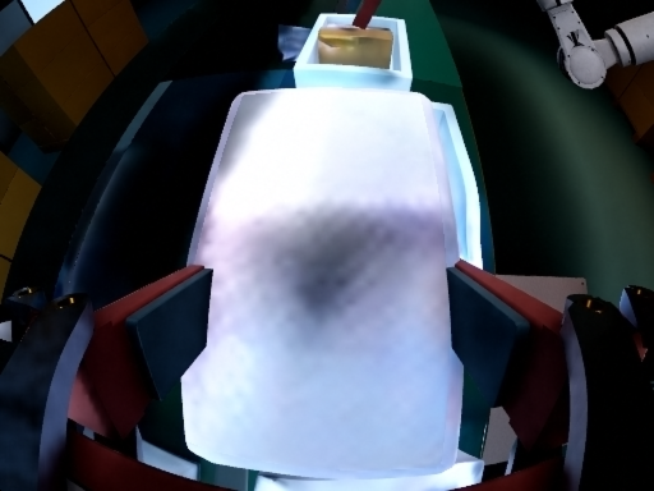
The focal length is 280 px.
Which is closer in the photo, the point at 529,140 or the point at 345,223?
the point at 345,223

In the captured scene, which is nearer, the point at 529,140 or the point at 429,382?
the point at 429,382

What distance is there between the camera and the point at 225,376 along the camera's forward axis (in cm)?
6.7

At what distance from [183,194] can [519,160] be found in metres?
1.725

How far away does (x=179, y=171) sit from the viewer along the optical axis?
456 millimetres

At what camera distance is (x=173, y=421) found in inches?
11.69

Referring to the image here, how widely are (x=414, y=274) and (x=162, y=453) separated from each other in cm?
41.7

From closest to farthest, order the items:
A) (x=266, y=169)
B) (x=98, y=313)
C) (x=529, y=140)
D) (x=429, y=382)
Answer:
(x=98, y=313), (x=429, y=382), (x=266, y=169), (x=529, y=140)

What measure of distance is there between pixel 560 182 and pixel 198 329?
1.969m

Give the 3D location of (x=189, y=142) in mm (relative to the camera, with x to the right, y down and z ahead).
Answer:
(-271, -203, 484)

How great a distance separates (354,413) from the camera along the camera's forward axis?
0.204ft

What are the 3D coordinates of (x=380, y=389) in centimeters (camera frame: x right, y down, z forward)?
(1.3, 3.7, 6.4)

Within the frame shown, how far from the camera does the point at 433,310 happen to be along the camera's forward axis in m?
0.071

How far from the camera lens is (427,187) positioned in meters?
0.084

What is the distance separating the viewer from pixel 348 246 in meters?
0.078

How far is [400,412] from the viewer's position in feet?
0.202

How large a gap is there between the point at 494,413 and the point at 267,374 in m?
0.802

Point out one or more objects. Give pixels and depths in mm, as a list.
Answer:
- packet (349, 269): 76 mm
